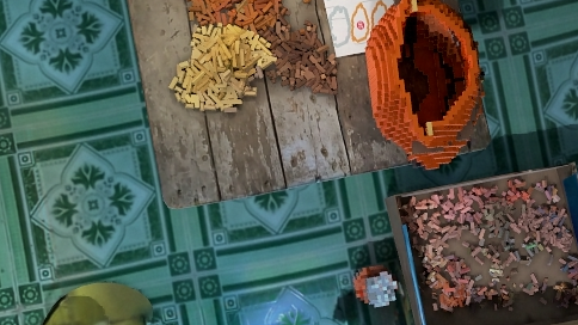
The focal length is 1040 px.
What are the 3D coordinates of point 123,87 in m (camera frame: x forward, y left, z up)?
(1.866, 0.295, 0.133)

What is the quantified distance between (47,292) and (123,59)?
1.421 feet

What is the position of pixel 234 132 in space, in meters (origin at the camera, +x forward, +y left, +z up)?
(1.561, 0.081, 0.046)

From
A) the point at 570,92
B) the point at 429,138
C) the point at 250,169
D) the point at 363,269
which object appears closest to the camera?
the point at 429,138

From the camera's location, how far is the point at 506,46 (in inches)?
75.49

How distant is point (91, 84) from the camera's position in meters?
1.86

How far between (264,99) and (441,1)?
0.30 metres

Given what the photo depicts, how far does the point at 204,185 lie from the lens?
1.55 m

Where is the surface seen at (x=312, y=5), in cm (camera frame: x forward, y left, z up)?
(158.8, -3.5, 23.8)

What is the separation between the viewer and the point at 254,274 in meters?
1.84

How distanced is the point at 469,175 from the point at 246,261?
0.43 m

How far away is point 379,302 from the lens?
1.76 metres

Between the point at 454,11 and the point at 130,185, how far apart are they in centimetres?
70.1

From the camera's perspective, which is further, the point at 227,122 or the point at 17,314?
the point at 17,314

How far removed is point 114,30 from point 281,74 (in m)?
0.44

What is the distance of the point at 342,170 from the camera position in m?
1.57

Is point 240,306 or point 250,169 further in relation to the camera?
point 240,306

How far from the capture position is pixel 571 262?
6.110 ft

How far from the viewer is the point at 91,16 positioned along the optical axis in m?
1.88

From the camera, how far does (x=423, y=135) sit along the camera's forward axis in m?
1.40

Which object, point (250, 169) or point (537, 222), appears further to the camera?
point (537, 222)

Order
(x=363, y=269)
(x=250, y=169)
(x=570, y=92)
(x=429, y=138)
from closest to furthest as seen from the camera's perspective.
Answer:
(x=429, y=138), (x=250, y=169), (x=363, y=269), (x=570, y=92)

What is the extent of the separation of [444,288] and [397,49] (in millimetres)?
589
